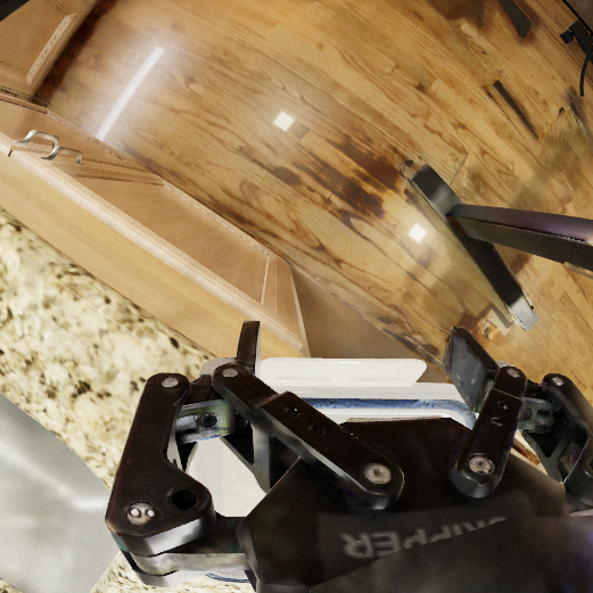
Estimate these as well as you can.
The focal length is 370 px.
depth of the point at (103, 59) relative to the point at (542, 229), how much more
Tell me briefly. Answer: Just about 324 mm.
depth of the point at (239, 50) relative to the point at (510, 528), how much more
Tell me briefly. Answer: Just about 872 mm.
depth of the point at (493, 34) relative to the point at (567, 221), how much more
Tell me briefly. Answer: Just about 403 mm.
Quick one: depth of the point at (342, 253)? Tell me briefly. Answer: 1079 mm or so.
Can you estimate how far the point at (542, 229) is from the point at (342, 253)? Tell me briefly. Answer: Straight line: 610 mm.
